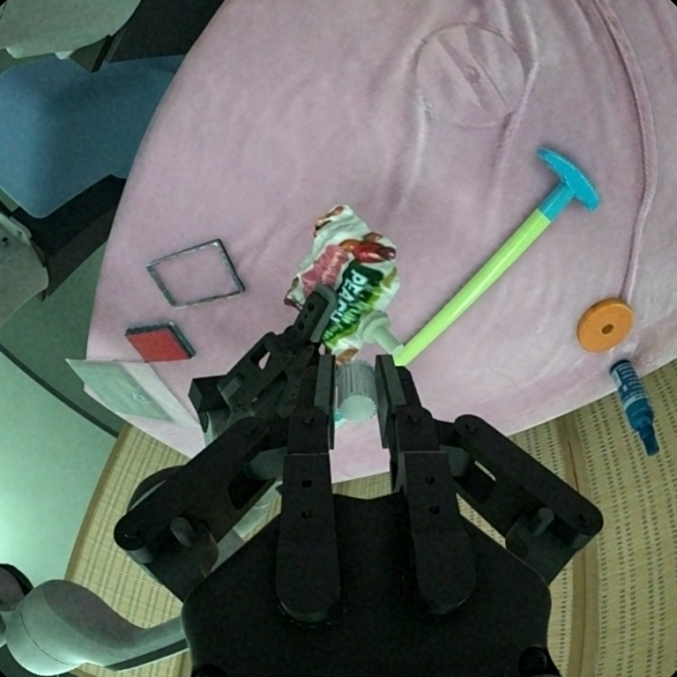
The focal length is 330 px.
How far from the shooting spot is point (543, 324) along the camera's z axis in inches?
13.71

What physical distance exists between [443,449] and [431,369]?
0.356 m

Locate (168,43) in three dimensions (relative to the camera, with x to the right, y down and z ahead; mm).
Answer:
(-207, -359, 243)

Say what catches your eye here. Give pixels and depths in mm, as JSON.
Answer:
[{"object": "dark blue bottle", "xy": [643, 415], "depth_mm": 290}, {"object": "translucent plastic bag", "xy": [145, 401], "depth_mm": 663}, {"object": "orange round disc", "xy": [606, 340], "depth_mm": 326}]

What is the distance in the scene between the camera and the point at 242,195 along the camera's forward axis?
0.298 m

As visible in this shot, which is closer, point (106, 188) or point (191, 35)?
point (191, 35)

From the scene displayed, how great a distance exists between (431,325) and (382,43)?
0.289m

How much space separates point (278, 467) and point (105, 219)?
27.29 inches

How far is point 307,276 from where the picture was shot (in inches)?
9.32

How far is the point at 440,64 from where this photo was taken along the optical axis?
7.24 inches

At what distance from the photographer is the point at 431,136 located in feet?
0.755

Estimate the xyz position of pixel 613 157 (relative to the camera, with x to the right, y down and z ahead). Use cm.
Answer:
(25.4, -16.7, 19.2)

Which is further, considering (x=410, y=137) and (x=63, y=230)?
(x=63, y=230)

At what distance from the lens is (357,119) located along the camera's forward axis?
23.1 cm

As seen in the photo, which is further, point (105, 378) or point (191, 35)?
point (105, 378)

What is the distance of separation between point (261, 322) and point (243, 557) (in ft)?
1.254

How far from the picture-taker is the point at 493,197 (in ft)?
0.844

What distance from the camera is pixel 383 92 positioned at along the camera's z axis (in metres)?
0.210
